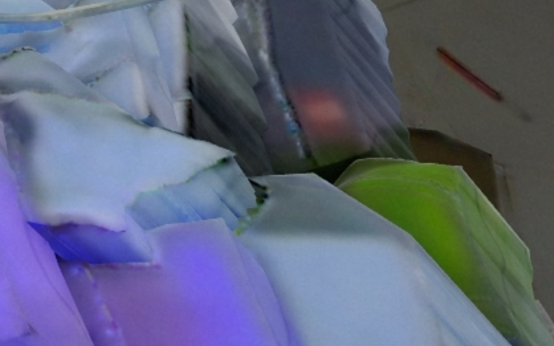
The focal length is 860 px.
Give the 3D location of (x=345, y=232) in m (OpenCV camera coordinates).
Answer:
(0.019, 0.017, 0.258)

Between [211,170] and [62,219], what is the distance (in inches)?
1.84

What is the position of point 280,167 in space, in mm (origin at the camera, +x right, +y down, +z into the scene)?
(1, -2, 353)

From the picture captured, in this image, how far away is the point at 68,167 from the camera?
234mm

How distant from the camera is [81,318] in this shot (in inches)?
8.55

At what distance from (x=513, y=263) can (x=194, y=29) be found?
15.0 cm

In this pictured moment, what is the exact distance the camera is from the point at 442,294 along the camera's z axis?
26.3 centimetres

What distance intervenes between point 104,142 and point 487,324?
0.130 meters

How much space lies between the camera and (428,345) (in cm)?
24.7

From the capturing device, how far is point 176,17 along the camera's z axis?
0.318 meters

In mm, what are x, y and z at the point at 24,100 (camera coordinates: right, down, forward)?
(-74, -22, 248)

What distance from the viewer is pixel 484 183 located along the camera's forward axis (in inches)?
51.51

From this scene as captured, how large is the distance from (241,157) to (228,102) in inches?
0.92

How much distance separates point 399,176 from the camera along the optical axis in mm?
328

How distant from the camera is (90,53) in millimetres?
282

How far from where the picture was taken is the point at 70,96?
25.3cm
